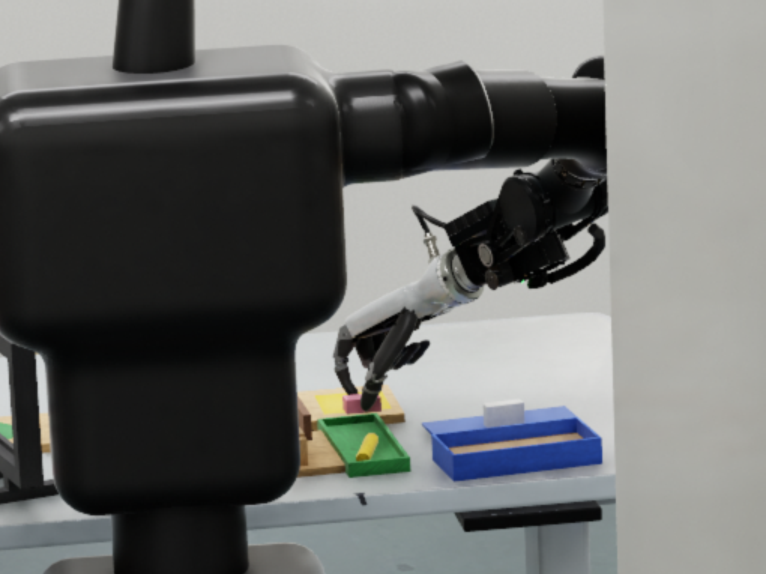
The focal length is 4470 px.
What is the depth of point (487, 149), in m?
3.988
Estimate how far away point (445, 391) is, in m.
4.657
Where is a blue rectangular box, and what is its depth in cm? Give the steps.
Pixel: (515, 456)
Endpoints: (432, 459), (602, 439)
Size in the image = √((602 - 432)² + (459 - 439)²) = 171 px
Actual size ≈ 16.8 cm
Distance = focal length · actual size / size in the image = 4470 · 16.8 / 171 = 439.2 cm
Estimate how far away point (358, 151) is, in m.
3.951
